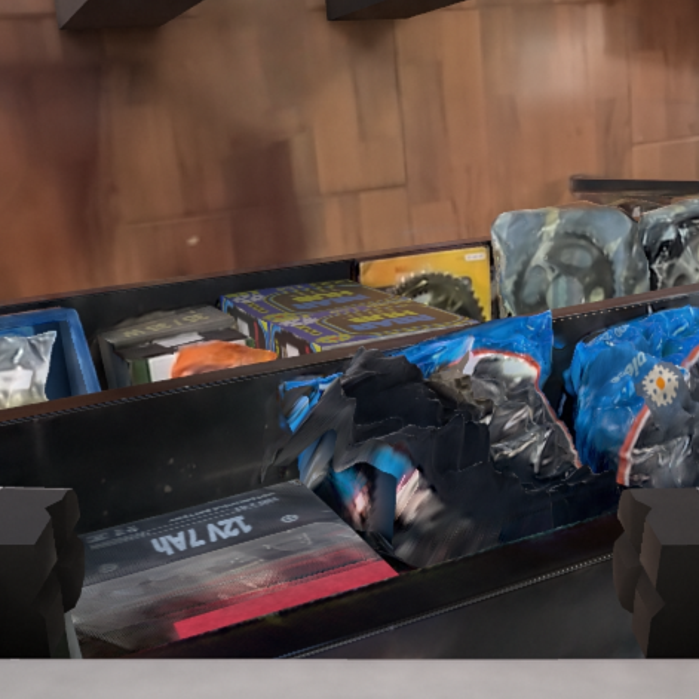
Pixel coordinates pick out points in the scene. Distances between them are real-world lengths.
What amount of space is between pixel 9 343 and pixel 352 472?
44.3 centimetres

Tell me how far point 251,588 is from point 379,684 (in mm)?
395

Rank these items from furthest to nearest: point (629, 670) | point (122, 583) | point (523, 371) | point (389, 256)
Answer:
point (389, 256), point (523, 371), point (122, 583), point (629, 670)

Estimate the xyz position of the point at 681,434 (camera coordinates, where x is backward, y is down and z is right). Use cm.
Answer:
(-63.8, 6.0, 23.7)

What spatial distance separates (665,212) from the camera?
1259 millimetres

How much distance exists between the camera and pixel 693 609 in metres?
0.115

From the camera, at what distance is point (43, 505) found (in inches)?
4.76

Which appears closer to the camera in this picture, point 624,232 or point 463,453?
point 463,453

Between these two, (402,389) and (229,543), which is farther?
(402,389)

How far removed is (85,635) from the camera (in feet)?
1.400

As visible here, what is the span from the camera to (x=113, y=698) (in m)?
0.074

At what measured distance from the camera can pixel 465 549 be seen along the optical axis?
0.547 m

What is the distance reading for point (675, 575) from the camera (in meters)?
0.113

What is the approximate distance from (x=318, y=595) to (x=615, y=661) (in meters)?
0.378

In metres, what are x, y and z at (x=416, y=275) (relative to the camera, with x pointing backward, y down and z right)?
(-1.125, -0.093, 0.084)

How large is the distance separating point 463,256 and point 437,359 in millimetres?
573

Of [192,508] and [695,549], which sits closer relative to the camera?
[695,549]

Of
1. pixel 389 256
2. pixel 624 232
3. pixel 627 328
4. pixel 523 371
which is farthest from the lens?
pixel 624 232

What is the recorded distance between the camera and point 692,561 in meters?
0.113

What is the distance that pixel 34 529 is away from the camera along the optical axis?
0.379 ft

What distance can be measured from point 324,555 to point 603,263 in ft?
2.799

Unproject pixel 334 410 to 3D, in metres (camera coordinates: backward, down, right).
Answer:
(-0.530, 0.036, -0.009)
